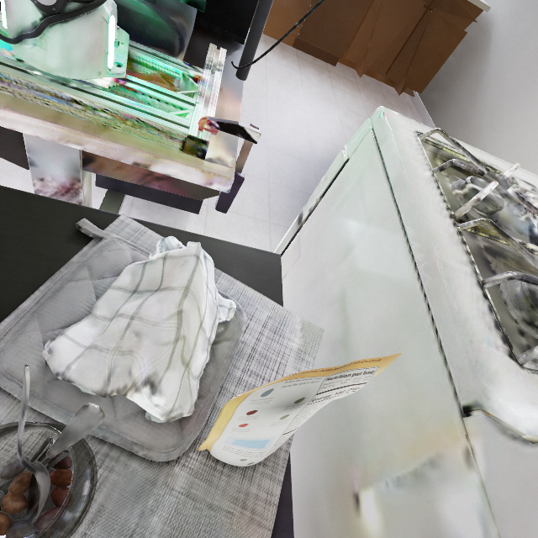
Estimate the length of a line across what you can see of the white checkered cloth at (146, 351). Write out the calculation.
Physical size ≈ 15.4 cm
Opposite edges: (101, 396), (215, 286)
Apparent size = √((215 − 101)² + (396 − 286)²) = 158 px
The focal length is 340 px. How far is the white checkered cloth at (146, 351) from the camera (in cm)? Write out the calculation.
Distance from the camera = focal length × physical size / apparent size = 340 × 15.4 / 158 = 33.1 cm
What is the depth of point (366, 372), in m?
0.28
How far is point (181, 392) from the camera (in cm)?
33.5
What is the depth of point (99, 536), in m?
0.28
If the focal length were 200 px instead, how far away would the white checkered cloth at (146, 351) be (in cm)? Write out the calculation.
Distance from the camera = focal length × physical size / apparent size = 200 × 15.4 / 158 = 19.5 cm
